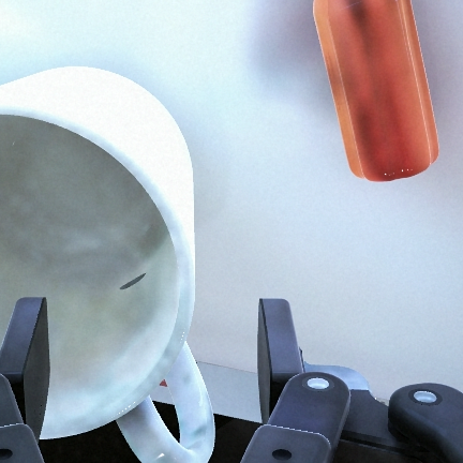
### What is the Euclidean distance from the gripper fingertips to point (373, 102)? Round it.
I'd put it at 12 centimetres.

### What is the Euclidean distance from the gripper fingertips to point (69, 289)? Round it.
I'd put it at 11 centimetres.

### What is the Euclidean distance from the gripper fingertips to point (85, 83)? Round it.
I'd put it at 9 centimetres.

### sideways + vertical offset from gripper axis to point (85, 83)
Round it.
Shift 2 centimetres left and 4 centimetres up.

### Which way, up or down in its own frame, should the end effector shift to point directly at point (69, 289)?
It's down.

